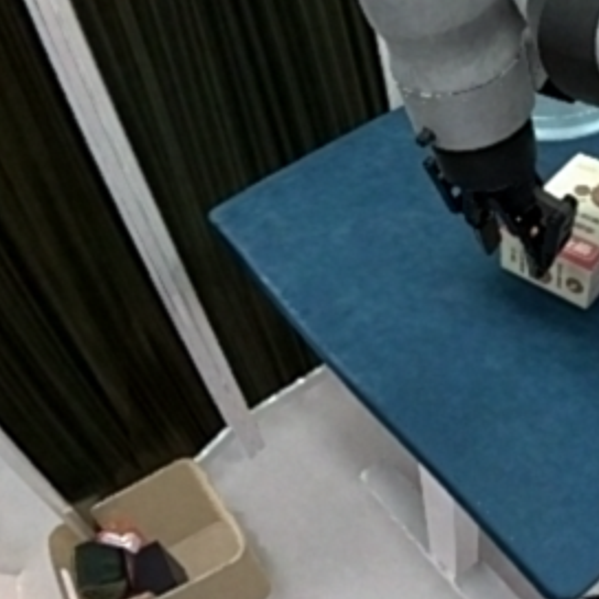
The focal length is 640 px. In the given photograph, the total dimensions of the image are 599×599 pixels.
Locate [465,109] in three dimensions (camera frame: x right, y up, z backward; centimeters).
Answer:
(10.0, 11.1, -35.8)

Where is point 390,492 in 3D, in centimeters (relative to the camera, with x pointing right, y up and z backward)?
(18.0, -37.7, -120.6)

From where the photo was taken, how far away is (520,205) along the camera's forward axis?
43.9 cm

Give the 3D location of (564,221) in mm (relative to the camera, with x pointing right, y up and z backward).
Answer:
(185, 51, -417)

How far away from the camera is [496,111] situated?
1.182 feet

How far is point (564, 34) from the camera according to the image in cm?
24.2

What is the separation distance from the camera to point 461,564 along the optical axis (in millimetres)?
1017

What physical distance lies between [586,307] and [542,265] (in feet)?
0.285

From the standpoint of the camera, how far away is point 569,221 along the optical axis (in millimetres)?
427

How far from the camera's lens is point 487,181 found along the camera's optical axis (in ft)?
1.355

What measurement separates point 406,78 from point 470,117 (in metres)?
0.045

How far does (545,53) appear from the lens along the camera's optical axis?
0.855 ft

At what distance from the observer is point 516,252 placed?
572mm

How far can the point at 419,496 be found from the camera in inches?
46.62
